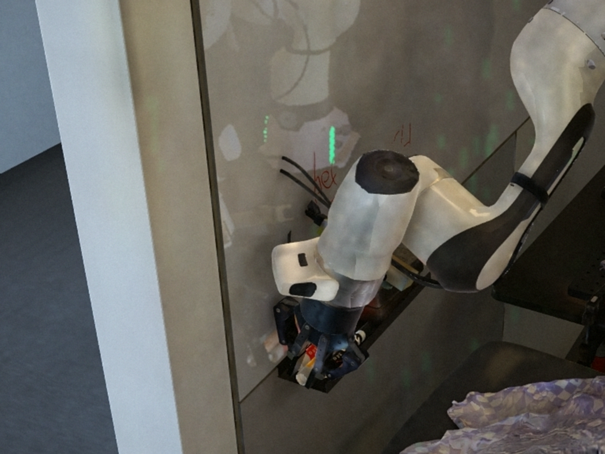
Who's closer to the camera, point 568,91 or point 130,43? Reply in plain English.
Between point 130,43 and point 568,91, the nearer to the camera turns out to be point 130,43.
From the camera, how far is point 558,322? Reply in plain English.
The distance from the camera to point 558,322 is 100.8 inches.
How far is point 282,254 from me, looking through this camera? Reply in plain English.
The image puts point 282,254 at a depth of 44.1 inches.
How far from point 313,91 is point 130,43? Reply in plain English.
The actual distance between point 130,43 and point 313,91 is close to 13.7 inches.
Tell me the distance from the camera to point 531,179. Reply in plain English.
The range from the camera to point 531,179 is 41.7 inches.
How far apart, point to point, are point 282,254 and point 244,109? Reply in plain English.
The direct distance between point 282,254 and point 244,109 works out to 6.8 inches.
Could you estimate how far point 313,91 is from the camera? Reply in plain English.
Relative to the camera, point 313,91 sits at a depth of 47.2 inches.
